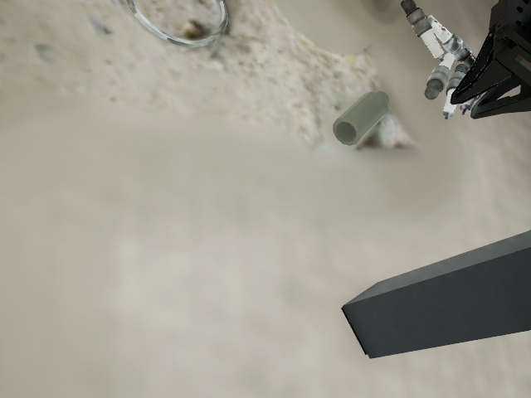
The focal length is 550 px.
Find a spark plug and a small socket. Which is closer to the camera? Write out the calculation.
Spark plug: pixel (421, 27), depth ≈ 56.2 cm
Small socket: pixel (346, 128), depth ≈ 46.8 cm
Compare the depths: 46.8 < 56.2
Closer to the camera: small socket
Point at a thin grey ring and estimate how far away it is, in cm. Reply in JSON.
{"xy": [181, 42], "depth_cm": 40.8}
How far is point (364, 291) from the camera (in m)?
0.41
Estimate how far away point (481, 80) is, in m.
0.47
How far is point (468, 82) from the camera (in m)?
0.51
